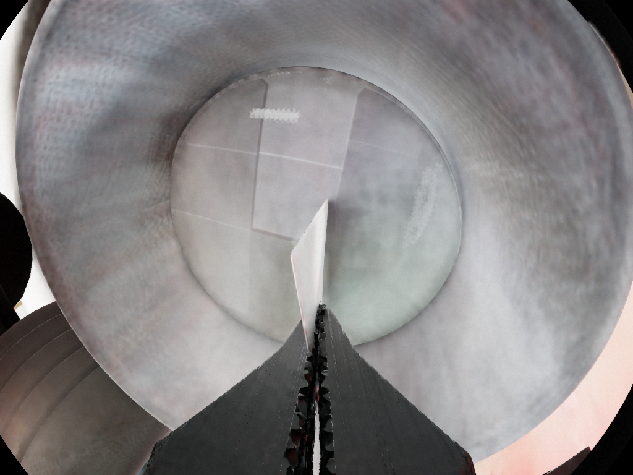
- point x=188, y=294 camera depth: 237 mm.
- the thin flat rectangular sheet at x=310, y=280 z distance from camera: 71 mm.
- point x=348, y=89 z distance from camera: 150 mm.
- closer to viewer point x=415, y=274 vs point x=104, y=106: Point x=104, y=106.
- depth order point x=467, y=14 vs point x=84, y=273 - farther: Point x=84, y=273.
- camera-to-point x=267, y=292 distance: 237 mm.
